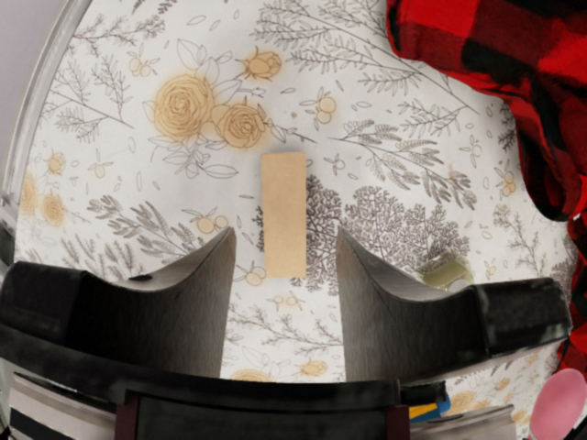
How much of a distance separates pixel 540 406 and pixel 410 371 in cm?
22.6

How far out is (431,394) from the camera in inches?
2.65

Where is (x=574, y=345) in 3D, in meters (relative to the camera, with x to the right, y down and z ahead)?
(0.287, 0.128, 0.186)

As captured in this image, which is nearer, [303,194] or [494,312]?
[494,312]

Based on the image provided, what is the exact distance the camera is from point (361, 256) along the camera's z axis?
0.103 metres

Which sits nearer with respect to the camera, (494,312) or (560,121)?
(494,312)

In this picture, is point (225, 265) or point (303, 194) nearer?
point (225, 265)

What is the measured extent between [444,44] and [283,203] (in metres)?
0.124

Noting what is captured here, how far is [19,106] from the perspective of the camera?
194 mm

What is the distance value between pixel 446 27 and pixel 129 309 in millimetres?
167

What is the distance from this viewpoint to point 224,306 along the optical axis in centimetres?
12.5

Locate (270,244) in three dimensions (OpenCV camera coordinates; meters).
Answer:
(-0.014, 0.014, 0.175)

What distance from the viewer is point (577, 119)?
0.100 m

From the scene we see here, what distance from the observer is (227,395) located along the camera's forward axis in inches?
1.04

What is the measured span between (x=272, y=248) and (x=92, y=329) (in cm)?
14.1

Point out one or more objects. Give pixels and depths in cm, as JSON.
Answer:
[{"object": "small tan wooden block", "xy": [284, 250], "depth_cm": 17.6}]

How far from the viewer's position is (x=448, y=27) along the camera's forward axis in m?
0.110

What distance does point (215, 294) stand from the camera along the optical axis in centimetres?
11.0
